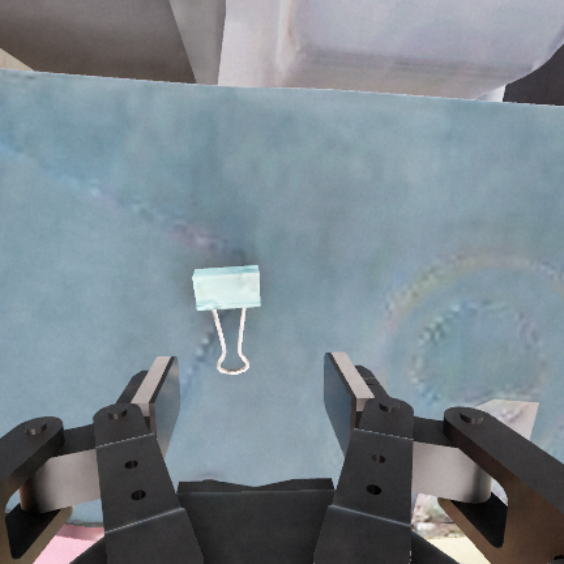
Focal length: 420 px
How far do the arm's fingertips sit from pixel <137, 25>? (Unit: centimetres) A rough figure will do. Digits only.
20
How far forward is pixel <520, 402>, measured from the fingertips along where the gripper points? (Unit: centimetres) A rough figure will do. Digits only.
6
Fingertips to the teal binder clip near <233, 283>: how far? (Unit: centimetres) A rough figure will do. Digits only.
6
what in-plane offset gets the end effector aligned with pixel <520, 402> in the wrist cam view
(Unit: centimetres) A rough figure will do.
right by 14, down by 4
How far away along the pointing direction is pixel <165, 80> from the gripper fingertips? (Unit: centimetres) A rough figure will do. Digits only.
21
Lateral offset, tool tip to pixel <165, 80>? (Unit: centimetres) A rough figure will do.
left by 6
